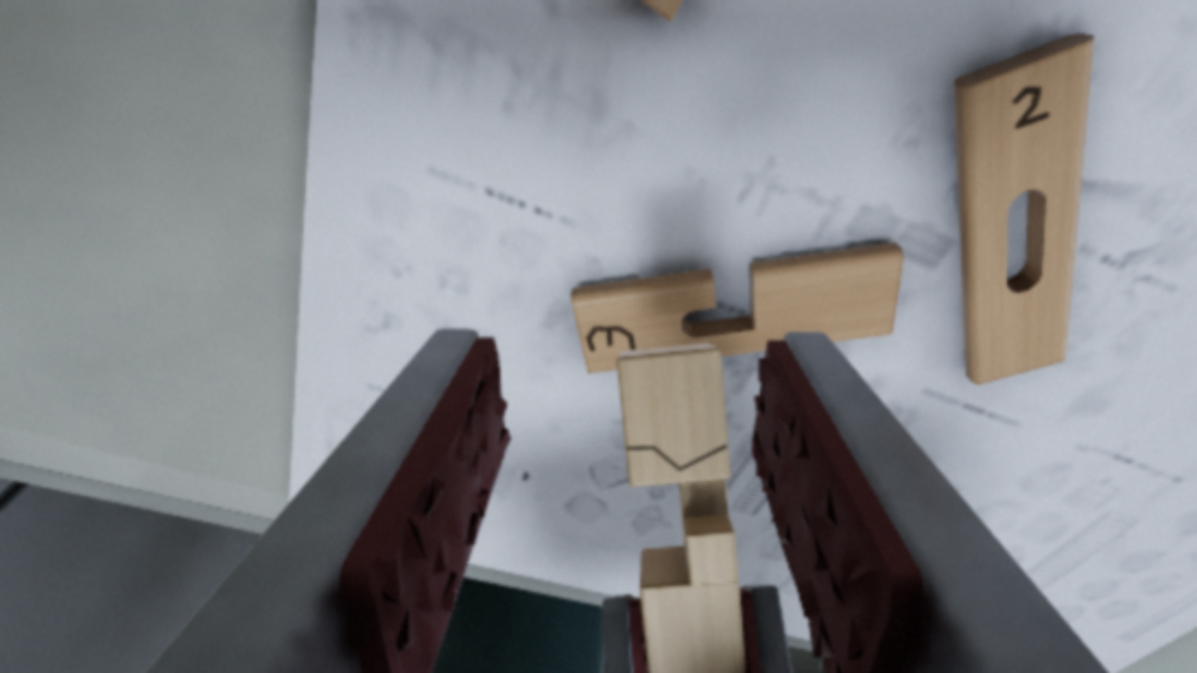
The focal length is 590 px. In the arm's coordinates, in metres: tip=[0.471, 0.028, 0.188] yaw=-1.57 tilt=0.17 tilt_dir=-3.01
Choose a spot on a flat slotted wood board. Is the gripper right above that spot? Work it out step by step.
Flat slotted wood board: pixel (1032, 90)
Where the gripper would land: (623, 165)
Gap right in the image ≈ 0.094 m
Gap up in the image ≈ 0.020 m
Image right, in the arm's axes = (cos(yaw), sin(yaw)) = (cos(-1.57), sin(-1.57)) = (0.001, -1.000)
Image up, in the arm's axes = (-sin(yaw), cos(yaw)) = (1.000, 0.001)
Move = gap right · image right + gap up · image up = 0.094 · (0.001, -1.000) + 0.020 · (1.000, 0.001) = (0.020, -0.094) m
Goal = tip + move = (0.471, 0.028) + (0.020, -0.094) = (0.491, -0.066) m
Distance to move = √(0.020² + (-0.094)²) = 0.096 m
Lined up (within 0.02 m)? 0.096 ≥ 0.02, so no
